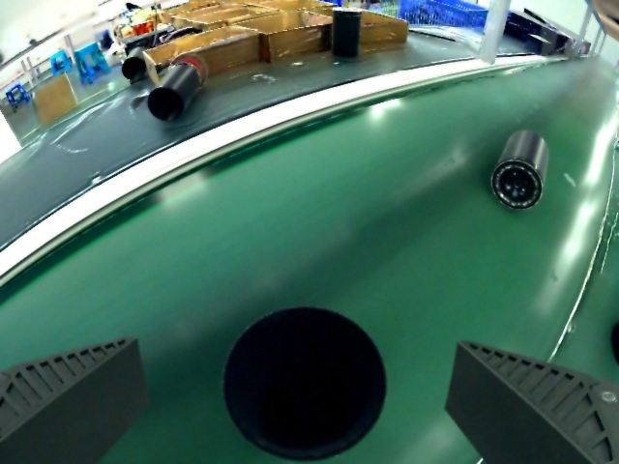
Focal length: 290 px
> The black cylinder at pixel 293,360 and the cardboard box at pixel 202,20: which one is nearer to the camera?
The black cylinder
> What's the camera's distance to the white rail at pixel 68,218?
0.267 meters
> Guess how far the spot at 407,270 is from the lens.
0.236 meters
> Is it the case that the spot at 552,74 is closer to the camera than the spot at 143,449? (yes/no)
No
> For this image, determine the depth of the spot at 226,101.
0.423 meters
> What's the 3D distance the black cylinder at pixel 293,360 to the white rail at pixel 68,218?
0.310 meters
